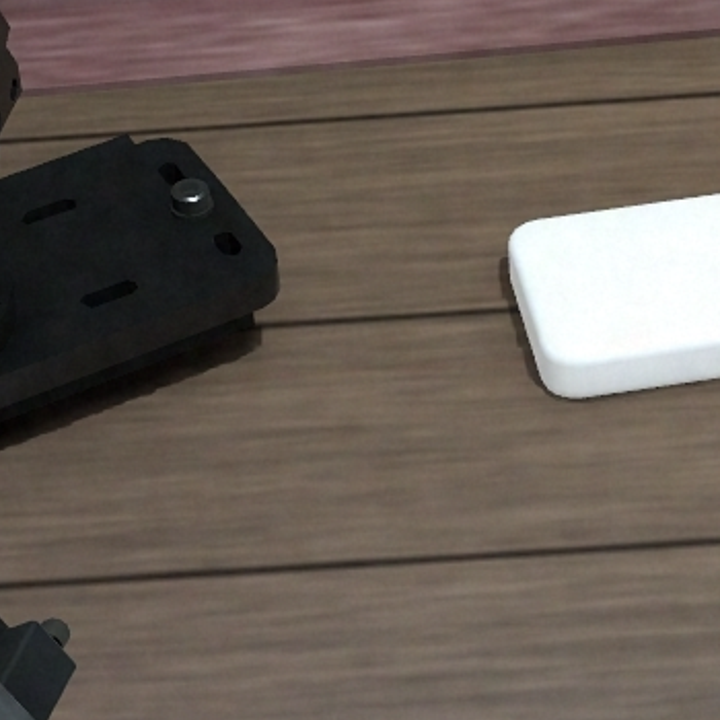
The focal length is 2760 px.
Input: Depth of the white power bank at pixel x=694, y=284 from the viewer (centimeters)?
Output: 72.8
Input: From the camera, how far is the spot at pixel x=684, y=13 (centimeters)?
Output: 84.4
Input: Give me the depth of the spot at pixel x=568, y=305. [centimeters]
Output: 72.4
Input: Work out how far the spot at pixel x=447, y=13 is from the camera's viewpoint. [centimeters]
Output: 84.9
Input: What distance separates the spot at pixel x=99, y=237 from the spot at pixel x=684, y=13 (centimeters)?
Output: 21.8
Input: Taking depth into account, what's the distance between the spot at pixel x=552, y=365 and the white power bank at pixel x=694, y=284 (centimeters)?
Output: 4.6
